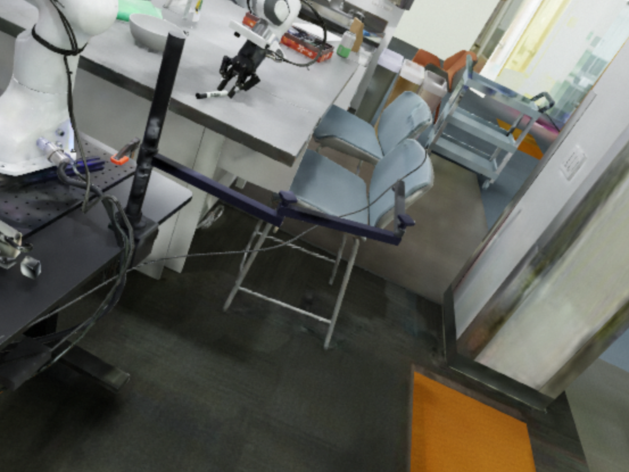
Would you say the spot at 301,49 or the spot at 411,268 is farther from the camera?
Answer: The spot at 411,268
How far is the spot at 602,92 from the spot at 593,341 in meters?
Answer: 1.11 metres
How far off is the spot at 122,59 from whoever took this picture in meters?
Answer: 1.44 metres
Distance of the spot at 122,59 relative to the spot at 301,49 in meters?
Answer: 1.03 metres
Which of these is closer to the viewer: the spot at 593,341 or the spot at 280,92?
Answer: The spot at 280,92
